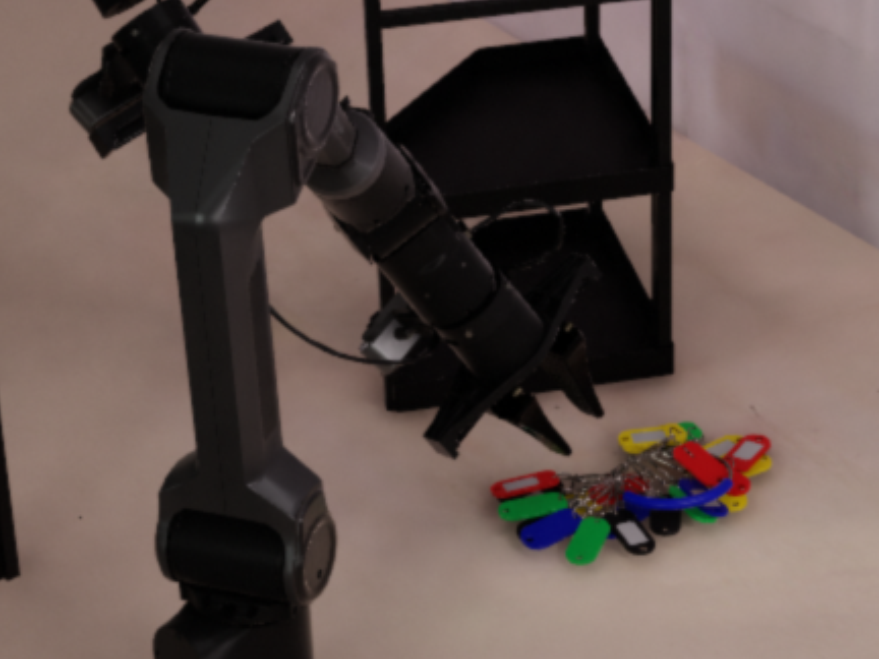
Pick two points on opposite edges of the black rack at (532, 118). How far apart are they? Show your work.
Real span ≈ 21.5 cm
Edge pixels: (368, 83), (670, 83)
Span in pixels = 670 - 368 = 302 px
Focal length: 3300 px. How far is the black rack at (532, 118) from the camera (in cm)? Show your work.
Depth = focal length * real span / span in pixels = 3300 * 21.5 / 302 = 234.9 cm
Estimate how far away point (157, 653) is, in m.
2.01
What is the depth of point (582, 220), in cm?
260.4
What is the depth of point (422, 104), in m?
2.45
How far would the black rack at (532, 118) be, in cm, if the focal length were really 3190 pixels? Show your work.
Depth = focal length * real span / span in pixels = 3190 * 21.5 / 302 = 227.1 cm
